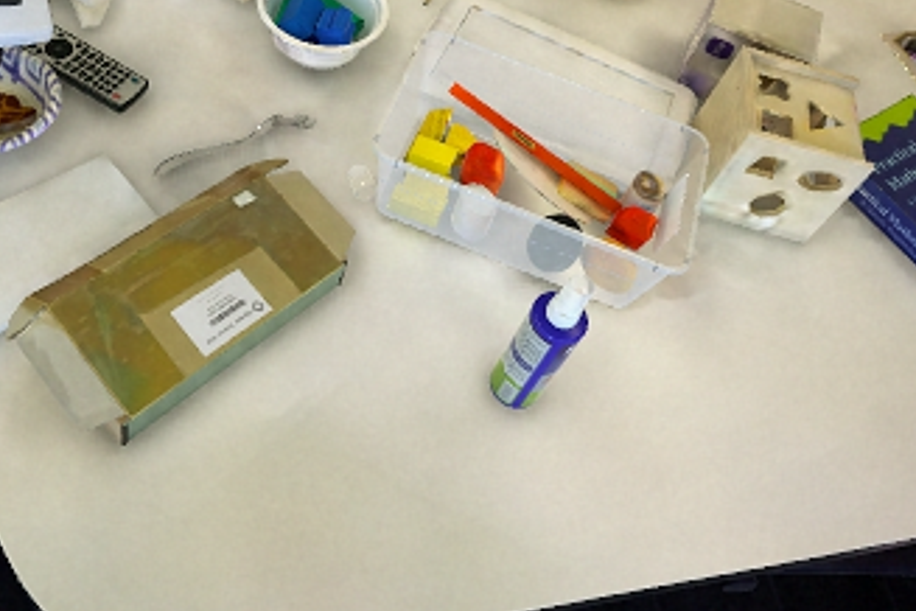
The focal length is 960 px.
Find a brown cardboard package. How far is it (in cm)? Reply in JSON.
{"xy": [169, 323], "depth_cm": 83.8}
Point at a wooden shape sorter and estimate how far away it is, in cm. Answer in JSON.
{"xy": [746, 155], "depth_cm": 102.6}
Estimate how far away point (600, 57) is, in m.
1.227
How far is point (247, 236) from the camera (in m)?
0.904
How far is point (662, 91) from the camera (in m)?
1.215
